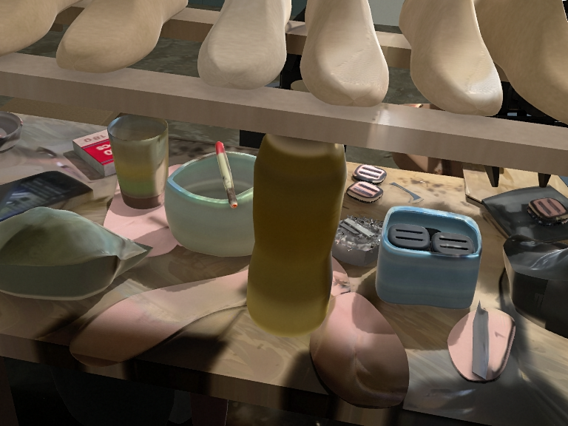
### How far is the yellow bottle near (x=302, y=205) to the spot at (x=427, y=84)? No need to be exact.
Straight line: 14 cm.

### Does the blue tub near (x=454, y=272) fall at a range of less than 41 cm from the camera?
no

### Going by depth from the camera, is the yellow bottle near (x=302, y=205) the nearer one relative to the buckle near (x=357, y=192)?
yes

### Which lies at a shorter distance from the camera: the spot at (x=292, y=78) or the pink insole near (x=345, y=365)?
The pink insole near (x=345, y=365).

### depth from camera for the spot at (x=280, y=9)
No need to be exact.
Approximately 59 cm.

### Tell me how far into the scene the spot at (x=363, y=385) sits, measured from the camera. No need to be exact.
61 cm, roughly.

### Please tell me the depth of the spot at (x=325, y=370) as seen from the camera. No need to be exact.
Around 63 cm.

